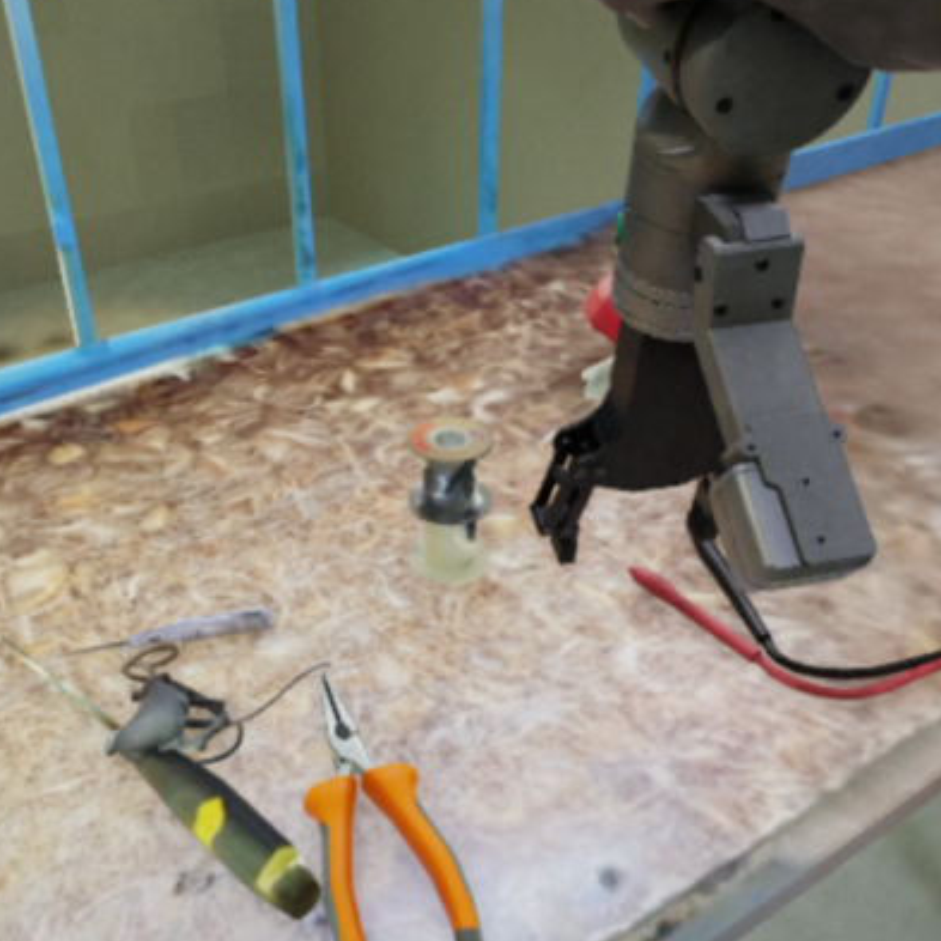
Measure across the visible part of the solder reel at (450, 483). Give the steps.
True span ≈ 6.6 cm
Edge pixels: (450, 417), (450, 523)
Span in pixels = 523 - 417 = 106 px
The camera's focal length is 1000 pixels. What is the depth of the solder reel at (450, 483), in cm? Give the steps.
Distance = focal length × true span / span in pixels = 1000 × 6.6 / 106 = 62.3 cm
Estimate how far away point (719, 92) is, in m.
0.315
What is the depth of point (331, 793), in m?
0.475
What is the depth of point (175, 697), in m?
0.522
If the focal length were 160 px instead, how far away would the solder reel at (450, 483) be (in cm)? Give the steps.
Distance = focal length × true span / span in pixels = 160 × 6.6 / 106 = 10.0 cm
